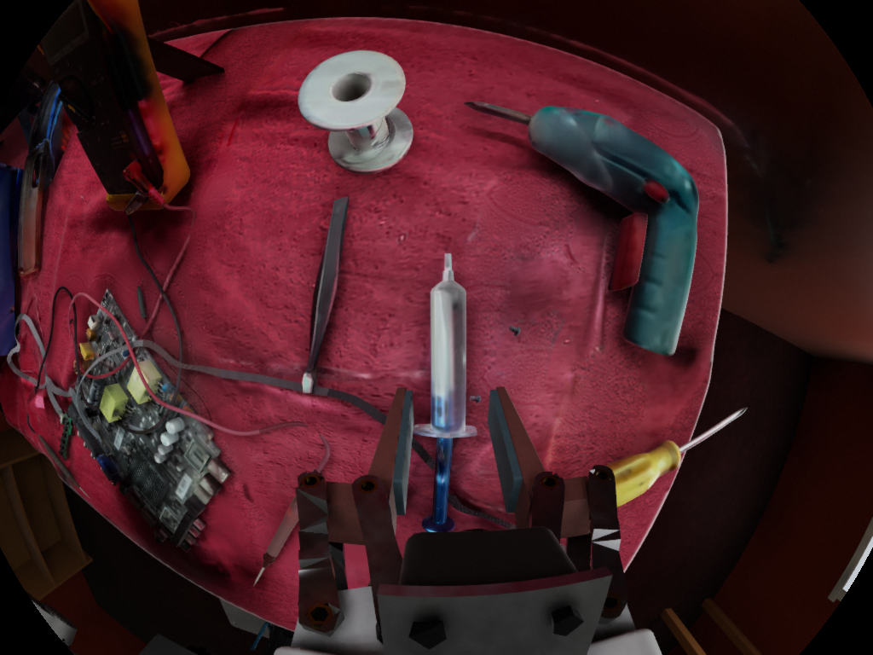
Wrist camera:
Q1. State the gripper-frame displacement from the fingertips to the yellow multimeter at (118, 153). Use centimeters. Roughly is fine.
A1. Head 21 centimeters to the left, 15 centimeters up and 2 centimeters forward.

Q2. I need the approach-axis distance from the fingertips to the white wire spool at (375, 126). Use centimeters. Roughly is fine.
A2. Still 5 centimeters.

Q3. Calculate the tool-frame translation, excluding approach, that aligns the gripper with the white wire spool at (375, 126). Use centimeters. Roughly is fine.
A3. Move 4 centimeters to the left and 14 centimeters up to align with the white wire spool at (375, 126).

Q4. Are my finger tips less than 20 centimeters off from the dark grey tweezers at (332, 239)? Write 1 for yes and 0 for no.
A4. 1

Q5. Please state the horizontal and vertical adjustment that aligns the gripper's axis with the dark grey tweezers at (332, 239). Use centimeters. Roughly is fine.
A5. The sideways and vertical offset from the gripper's axis to the dark grey tweezers at (332, 239) is 7 centimeters to the left and 8 centimeters up.

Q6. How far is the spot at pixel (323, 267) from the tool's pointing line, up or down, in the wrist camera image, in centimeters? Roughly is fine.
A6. Moving 6 centimeters up aligns it.

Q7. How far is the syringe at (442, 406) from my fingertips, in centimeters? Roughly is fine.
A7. About 1 centimeter from the syringe at (442, 406).

